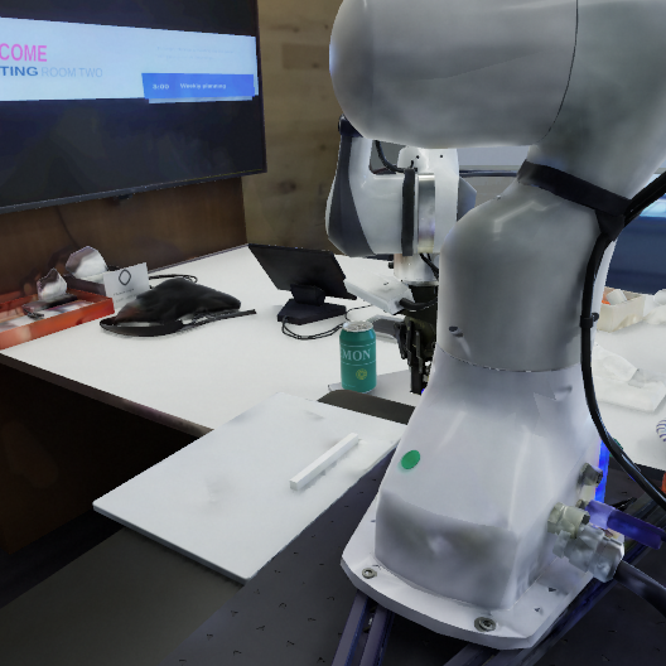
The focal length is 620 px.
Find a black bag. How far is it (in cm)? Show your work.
Position in the image: (184, 295)
Edge pixels: (99, 323), (225, 293)
Size in the image = √((225 - 99)² + (323 - 293)²) = 130 px
Real size ≈ 33.9 cm
Depth = focal length · real size / size in the image = 620 · 33.9 / 130 = 161.7 cm
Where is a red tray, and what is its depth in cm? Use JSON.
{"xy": [5, 312], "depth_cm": 171.5}
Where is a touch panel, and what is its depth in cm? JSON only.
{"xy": [307, 285], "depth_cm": 156.7}
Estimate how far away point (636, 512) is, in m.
0.496
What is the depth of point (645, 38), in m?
0.332
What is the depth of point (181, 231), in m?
2.215
